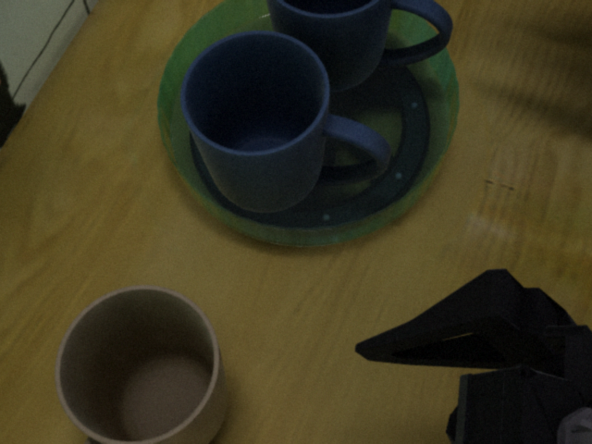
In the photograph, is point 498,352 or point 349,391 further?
point 349,391

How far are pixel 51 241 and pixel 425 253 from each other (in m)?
0.261

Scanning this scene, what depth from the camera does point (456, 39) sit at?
2.119 feet

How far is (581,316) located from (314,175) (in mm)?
195

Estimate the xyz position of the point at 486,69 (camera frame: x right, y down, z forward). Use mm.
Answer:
(142, -114, 632)

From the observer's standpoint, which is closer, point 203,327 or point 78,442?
point 203,327

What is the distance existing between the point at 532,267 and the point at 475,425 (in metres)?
0.358

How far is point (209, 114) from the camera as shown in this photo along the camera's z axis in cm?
54.7

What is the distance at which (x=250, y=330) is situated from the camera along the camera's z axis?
0.554 metres

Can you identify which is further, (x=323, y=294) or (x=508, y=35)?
(x=508, y=35)

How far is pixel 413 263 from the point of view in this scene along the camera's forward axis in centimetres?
56.9

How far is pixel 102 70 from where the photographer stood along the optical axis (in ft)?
2.136

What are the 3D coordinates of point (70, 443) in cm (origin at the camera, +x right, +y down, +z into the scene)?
(-14.2, 14.0, 52.8)

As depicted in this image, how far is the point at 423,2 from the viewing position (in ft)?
1.776

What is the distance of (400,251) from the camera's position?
573mm

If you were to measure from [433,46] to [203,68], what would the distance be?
160 mm

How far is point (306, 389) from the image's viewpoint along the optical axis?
535mm
